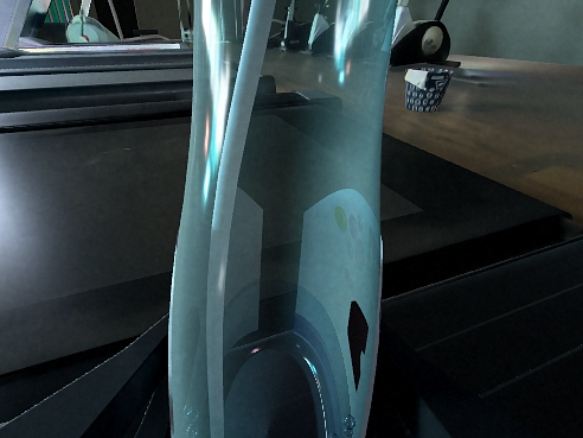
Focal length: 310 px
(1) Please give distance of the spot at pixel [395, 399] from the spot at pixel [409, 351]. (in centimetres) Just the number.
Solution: 1.0
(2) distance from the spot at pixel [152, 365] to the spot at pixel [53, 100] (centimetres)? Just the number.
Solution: 138.9
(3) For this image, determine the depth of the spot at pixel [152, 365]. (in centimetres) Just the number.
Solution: 7.0
